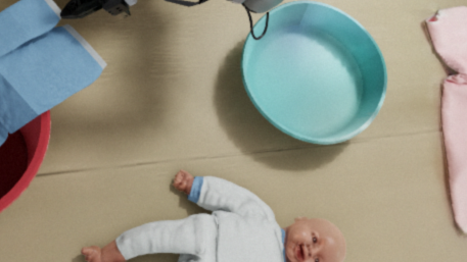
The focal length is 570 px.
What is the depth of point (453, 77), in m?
1.42
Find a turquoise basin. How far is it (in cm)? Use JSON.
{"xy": [306, 49], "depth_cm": 135.0}
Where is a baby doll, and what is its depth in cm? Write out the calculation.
Pixel: (226, 242)
Endpoints: (120, 234), (342, 234)
Size in the image = 342 - 120 = 222 px
True size ~ 42.6 cm
Depth = focal length * true size / size in the image = 570 * 42.6 / 222 = 109.4 cm
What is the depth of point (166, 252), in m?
1.08
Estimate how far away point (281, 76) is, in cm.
131.1
